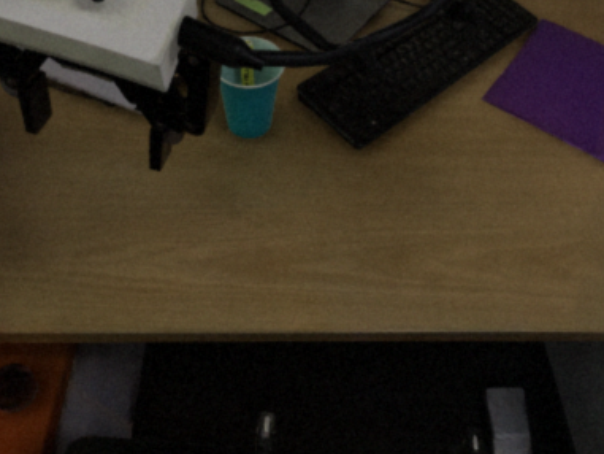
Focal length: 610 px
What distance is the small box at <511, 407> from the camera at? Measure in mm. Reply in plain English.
I'd say 1399 mm.

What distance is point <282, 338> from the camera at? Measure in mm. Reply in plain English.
I'd say 718 mm.

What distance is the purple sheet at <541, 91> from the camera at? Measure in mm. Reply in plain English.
I'd say 933 mm.

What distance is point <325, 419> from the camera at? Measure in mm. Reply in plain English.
I'd say 1393 mm.

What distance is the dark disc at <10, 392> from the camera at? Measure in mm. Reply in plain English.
I'd say 859 mm.

